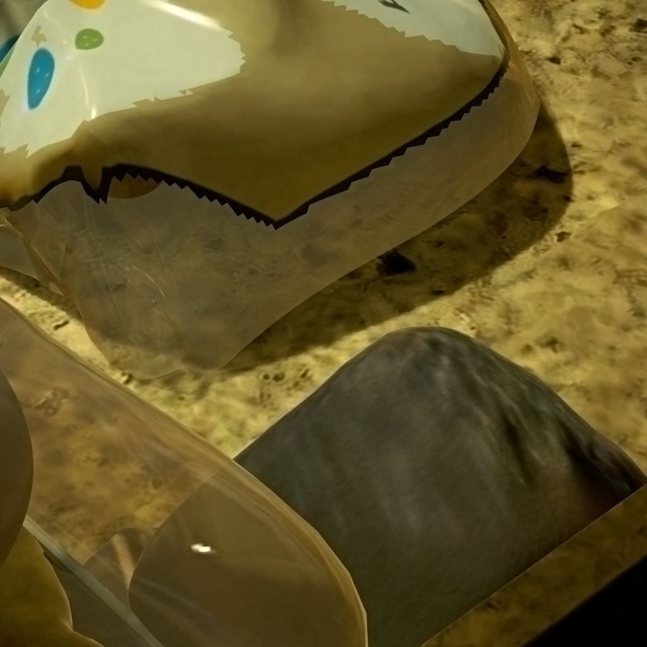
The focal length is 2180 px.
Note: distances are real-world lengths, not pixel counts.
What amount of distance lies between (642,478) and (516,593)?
109 millimetres

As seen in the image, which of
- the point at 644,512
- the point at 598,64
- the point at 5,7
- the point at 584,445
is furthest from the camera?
the point at 598,64

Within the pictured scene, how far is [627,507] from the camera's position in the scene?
0.670 metres

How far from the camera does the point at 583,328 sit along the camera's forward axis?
0.871 meters

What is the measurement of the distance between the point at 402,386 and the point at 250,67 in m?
0.192

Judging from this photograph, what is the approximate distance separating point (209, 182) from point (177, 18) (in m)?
0.070

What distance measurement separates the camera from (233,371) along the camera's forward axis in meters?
0.860

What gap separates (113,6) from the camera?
0.865m

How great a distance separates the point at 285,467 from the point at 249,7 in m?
0.225

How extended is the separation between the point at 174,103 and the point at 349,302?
11.7 centimetres

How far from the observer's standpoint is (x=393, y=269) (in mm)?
899

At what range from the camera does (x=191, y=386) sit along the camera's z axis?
855 millimetres

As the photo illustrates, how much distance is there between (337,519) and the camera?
692 millimetres

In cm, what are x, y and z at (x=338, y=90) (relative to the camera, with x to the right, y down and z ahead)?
(0.6, -9.1, 85.3)

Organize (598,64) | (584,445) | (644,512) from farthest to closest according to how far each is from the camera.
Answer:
1. (598,64)
2. (584,445)
3. (644,512)

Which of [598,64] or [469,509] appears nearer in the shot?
[469,509]

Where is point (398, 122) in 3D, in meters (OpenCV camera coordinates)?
(0.030, -0.080, 0.865)

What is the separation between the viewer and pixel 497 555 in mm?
678

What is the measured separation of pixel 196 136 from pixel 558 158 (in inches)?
7.48

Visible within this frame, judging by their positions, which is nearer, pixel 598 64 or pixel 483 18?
pixel 483 18

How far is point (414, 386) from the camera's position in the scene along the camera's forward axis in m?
0.699

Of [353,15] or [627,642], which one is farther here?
[353,15]

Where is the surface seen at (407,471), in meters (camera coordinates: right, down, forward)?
(0.027, 0.047, 0.692)
